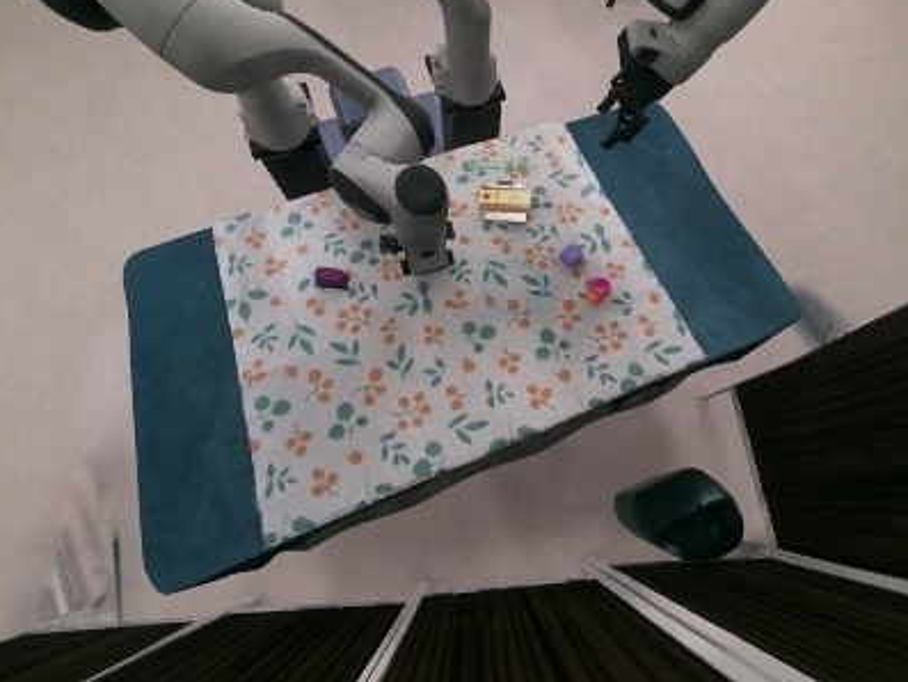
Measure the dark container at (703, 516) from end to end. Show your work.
Real span ≈ 32.7 cm
Endpoints: (633, 535), (735, 501)
Span in the image = √((735 - 633)² + (535 - 501)²) = 108 px
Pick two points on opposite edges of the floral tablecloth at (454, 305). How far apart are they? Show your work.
Real span ≈ 91.0 cm
Endpoints: (240, 395), (628, 233)
Span in the image = √((628 - 240)² + (395 - 233)²) = 420 px
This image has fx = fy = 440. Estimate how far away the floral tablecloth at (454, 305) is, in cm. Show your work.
Depth = focal length × real span / span in the image = 440 × 91.0 / 420 = 95.3 cm
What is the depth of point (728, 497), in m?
1.187
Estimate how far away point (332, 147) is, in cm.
154.4
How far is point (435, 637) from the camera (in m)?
0.855
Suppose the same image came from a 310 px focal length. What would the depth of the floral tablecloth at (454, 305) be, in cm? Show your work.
Depth = focal length × real span / span in the image = 310 × 91.0 / 420 = 67.2 cm
